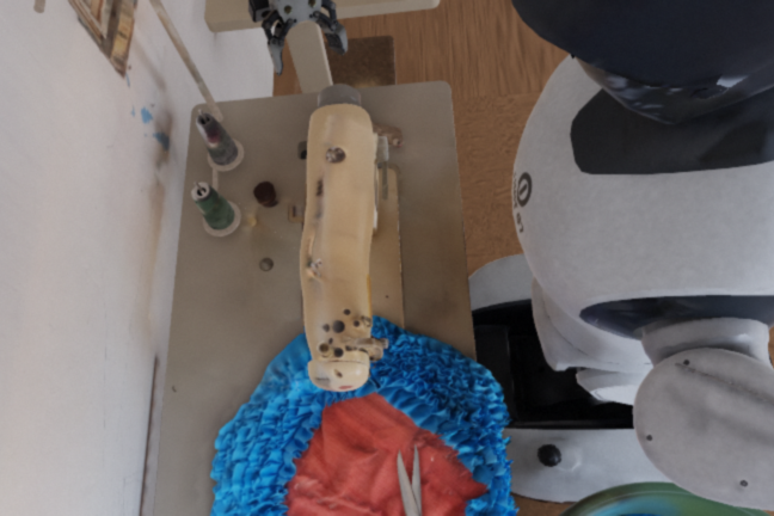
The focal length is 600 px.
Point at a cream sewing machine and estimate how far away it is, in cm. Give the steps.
Pixel: (332, 225)
Edge pixels: (341, 104), (356, 389)
Apparent span = √((356 − 341)² + (389 − 104)²) = 285 px
Physical span ≈ 44.8 cm
Depth = focal length × physical span ÷ apparent span = 600 × 44.8 ÷ 285 = 94.3 cm
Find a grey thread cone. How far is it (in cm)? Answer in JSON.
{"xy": [215, 140], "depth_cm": 112.8}
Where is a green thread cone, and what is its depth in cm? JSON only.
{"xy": [212, 204], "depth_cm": 107.4}
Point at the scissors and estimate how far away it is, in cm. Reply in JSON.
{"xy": [411, 502], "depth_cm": 93.4}
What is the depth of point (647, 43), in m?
0.336
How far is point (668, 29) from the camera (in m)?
0.326
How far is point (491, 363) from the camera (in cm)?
154.7
